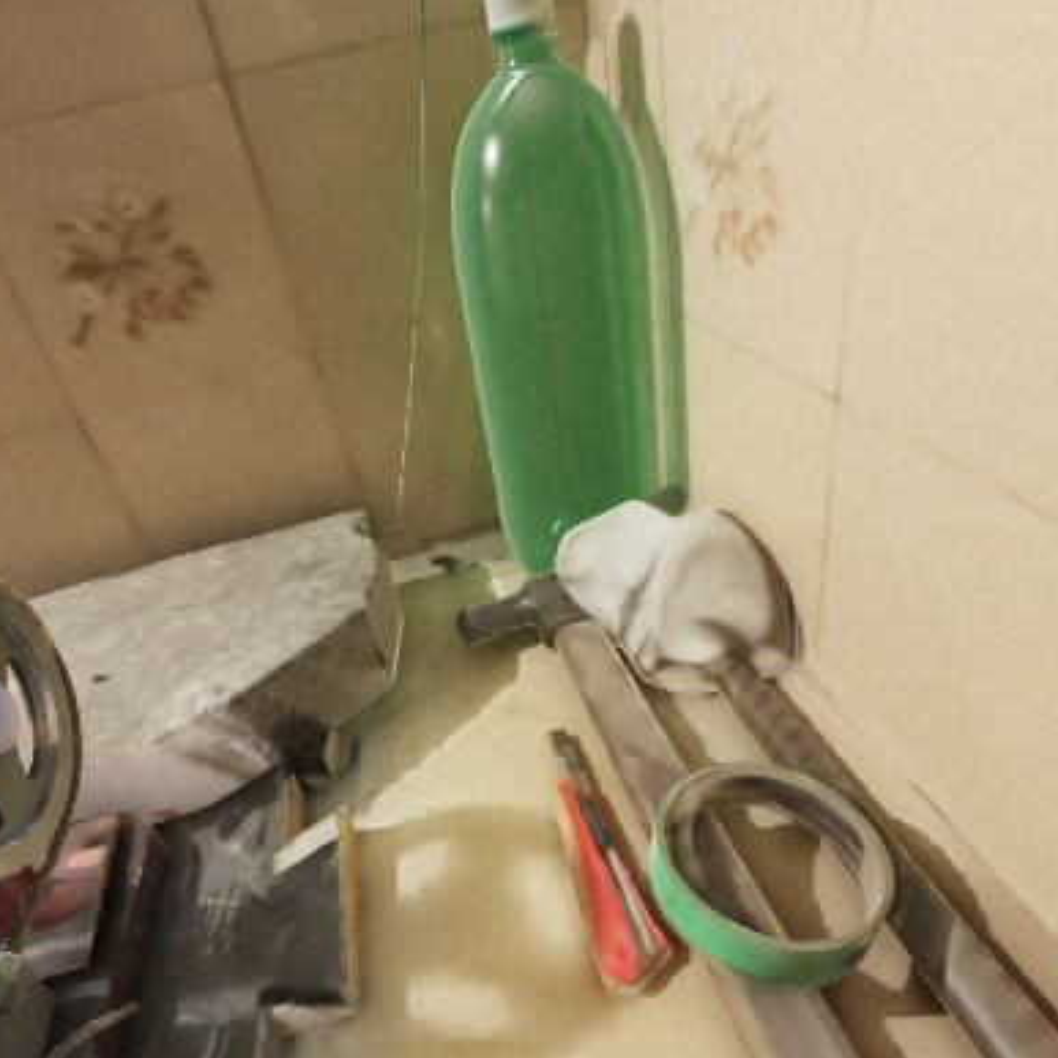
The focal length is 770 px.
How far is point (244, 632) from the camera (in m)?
0.42
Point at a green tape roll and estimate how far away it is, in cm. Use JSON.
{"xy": [824, 810], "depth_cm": 31.7}
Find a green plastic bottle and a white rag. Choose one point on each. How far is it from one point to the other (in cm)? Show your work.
Green plastic bottle: at (586, 370), depth ≈ 42.4 cm
White rag: at (630, 556), depth ≈ 44.9 cm
Offset across the image ≈ 10.5 cm
Depth offset = 44.9 - 42.4 = 2.5 cm
Distance = √(offset across the image² + depth offset²) = √(10.5² + 2.5²) = 10.8 cm
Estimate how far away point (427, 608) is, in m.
0.54
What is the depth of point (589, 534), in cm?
46.3
